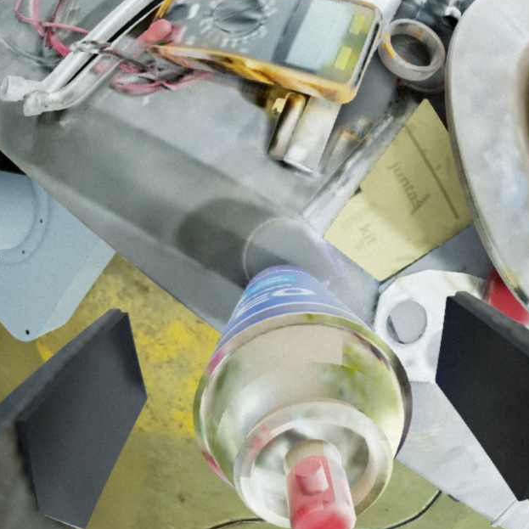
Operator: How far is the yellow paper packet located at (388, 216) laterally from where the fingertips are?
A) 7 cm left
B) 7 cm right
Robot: B)
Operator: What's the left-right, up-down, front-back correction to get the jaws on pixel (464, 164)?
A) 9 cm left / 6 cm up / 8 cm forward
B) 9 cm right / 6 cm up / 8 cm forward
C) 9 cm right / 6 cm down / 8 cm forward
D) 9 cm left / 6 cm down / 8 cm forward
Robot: B)
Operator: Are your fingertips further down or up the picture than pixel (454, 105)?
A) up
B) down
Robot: B)
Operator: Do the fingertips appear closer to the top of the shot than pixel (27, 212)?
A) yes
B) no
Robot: B)
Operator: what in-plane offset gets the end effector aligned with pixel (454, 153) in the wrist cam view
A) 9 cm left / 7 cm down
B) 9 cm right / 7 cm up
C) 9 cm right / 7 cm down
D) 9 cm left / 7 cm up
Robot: B)
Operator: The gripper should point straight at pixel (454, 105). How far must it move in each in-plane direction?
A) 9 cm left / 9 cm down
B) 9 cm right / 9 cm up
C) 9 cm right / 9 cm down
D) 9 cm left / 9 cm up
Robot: B)
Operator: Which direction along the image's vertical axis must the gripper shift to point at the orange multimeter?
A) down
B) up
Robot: B)
